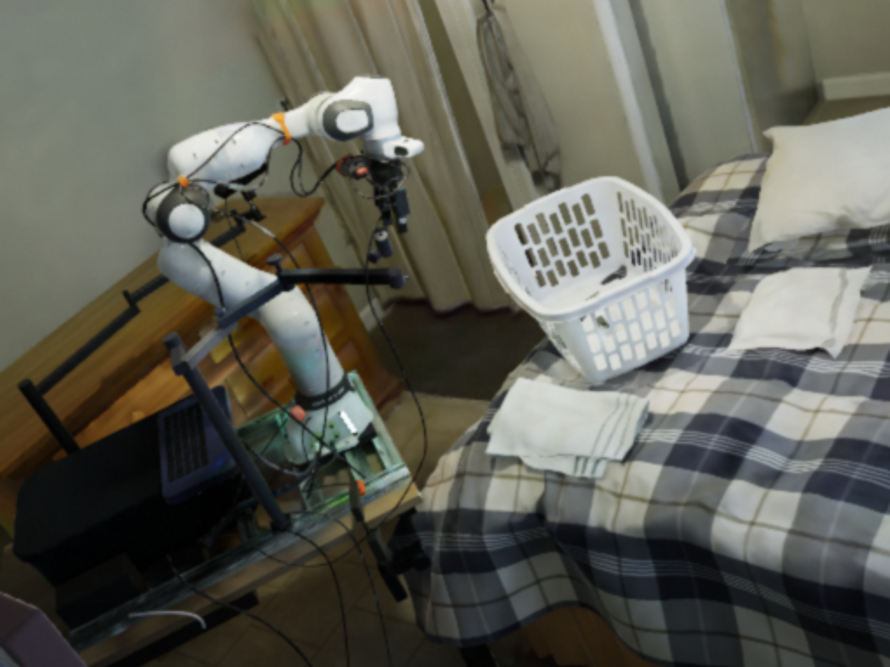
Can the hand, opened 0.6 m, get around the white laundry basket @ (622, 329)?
yep
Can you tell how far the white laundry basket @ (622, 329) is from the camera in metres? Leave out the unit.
2.56
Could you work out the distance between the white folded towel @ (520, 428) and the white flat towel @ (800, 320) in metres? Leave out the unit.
0.68
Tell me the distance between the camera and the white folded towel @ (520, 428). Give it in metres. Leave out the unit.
2.30
